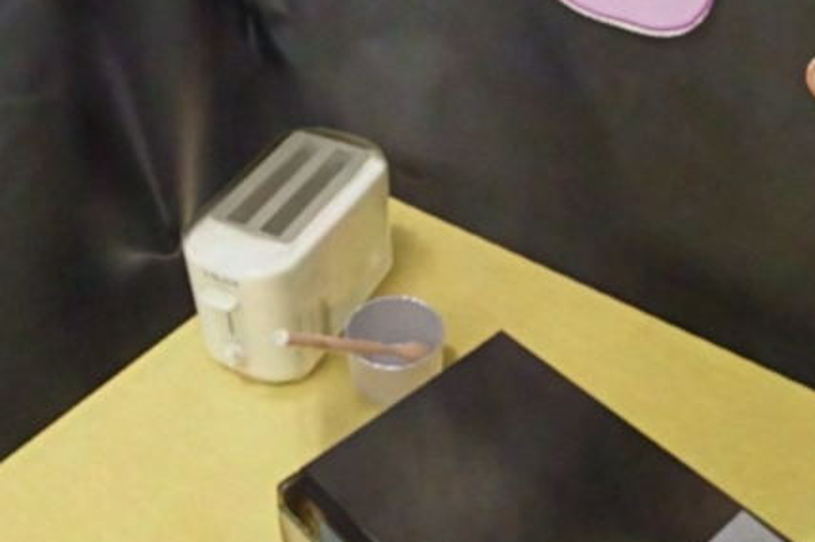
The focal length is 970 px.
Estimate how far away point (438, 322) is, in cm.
97.7
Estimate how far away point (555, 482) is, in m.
0.651
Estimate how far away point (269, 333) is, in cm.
95.8
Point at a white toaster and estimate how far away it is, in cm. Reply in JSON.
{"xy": [280, 271], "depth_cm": 91.4}
